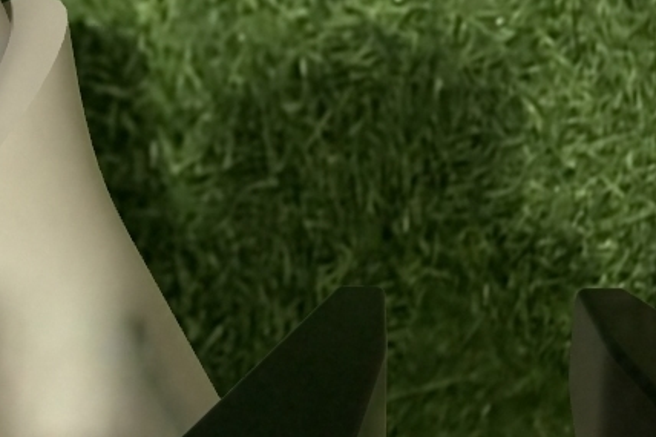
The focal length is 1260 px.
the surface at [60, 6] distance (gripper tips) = 10.2 cm
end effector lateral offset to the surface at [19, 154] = 5.6 cm left
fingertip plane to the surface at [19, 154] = 5.8 cm
